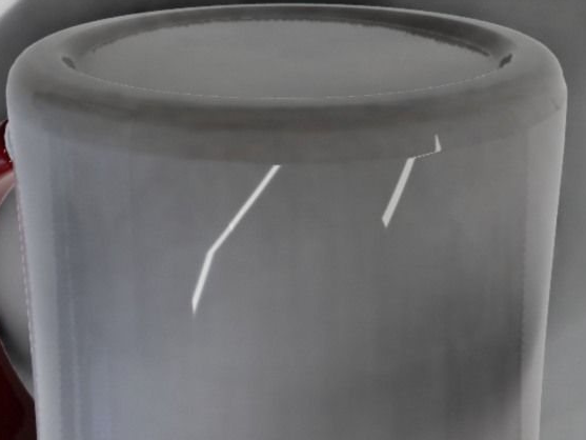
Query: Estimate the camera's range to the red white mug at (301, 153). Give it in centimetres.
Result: Roughly 7.6 centimetres
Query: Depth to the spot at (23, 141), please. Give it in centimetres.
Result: Roughly 9.0 centimetres
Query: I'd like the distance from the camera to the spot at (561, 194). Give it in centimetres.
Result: Roughly 15.8 centimetres
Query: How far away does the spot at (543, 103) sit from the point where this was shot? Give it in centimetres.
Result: Roughly 8.9 centimetres
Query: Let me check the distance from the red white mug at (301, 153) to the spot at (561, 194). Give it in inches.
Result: Roughly 3.8 inches
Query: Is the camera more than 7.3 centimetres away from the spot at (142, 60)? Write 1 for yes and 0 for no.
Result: 1
